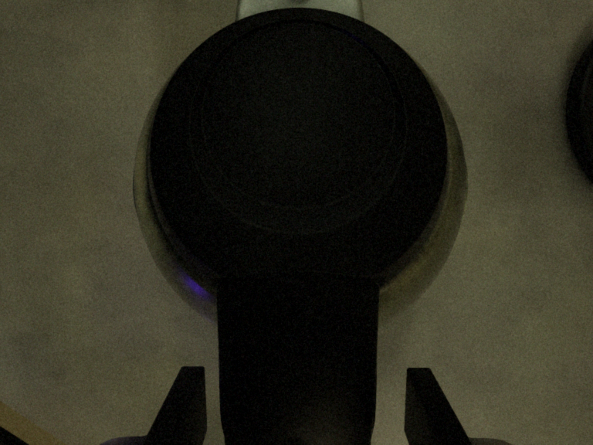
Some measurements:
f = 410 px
The point at (91, 297) and the point at (185, 232) differ in depth, and the closer of them is the point at (185, 232).
The point at (330, 178) lies at roughly 10.8 cm from the camera.
From the lens, the point at (167, 266) is about 12.3 cm away.
The distance from the camera to the point at (9, 246) comes out to 31.5 cm.
In this image, the depth of the point at (375, 79) is roughly 11.3 cm.
The camera is separated from the point at (161, 413) by 10.3 cm.
